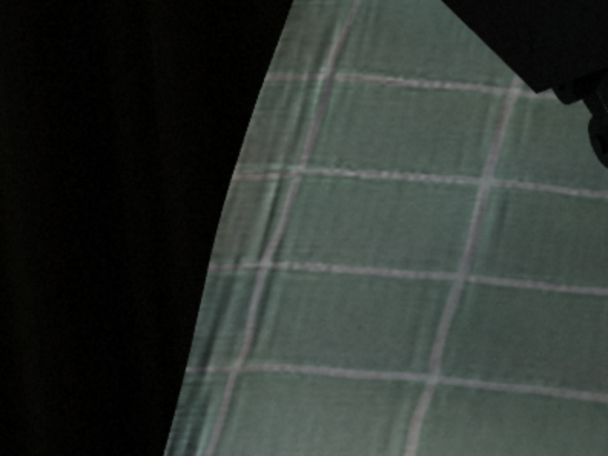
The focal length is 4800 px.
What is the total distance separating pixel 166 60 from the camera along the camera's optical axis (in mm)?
1623

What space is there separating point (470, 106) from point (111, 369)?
47.2cm

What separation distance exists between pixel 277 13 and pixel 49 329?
13.9 centimetres

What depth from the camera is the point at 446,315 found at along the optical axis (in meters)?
1.169

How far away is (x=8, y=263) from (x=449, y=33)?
1.337 ft

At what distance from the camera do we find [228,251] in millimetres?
1201

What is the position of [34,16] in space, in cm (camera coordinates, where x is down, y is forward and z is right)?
(-7.0, 158.6, -8.9)

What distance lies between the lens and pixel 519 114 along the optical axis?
123.3 cm

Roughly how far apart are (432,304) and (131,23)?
450mm

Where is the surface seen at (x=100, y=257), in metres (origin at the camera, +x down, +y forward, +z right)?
(0.010, 1.657, -0.070)

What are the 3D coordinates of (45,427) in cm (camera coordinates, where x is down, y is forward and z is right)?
(7.0, 168.7, -9.1)

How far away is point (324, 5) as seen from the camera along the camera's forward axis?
1.274 m

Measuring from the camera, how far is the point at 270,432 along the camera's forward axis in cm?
114.2

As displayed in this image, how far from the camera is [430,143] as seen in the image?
48.26 inches

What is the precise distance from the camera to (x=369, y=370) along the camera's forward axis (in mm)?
1156

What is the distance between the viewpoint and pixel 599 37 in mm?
909

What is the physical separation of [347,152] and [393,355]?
0.279 ft

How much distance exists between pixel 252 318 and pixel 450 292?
4.9cm
